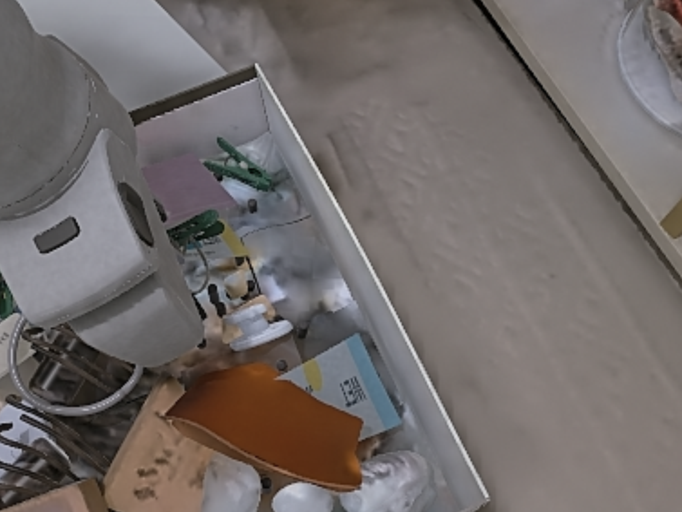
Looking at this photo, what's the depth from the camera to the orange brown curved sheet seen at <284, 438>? 433 mm or so.
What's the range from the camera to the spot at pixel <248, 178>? Its depth is about 538 mm.
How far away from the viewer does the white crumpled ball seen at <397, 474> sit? That's 436 mm.
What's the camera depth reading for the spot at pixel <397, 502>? 430 mm, roughly.
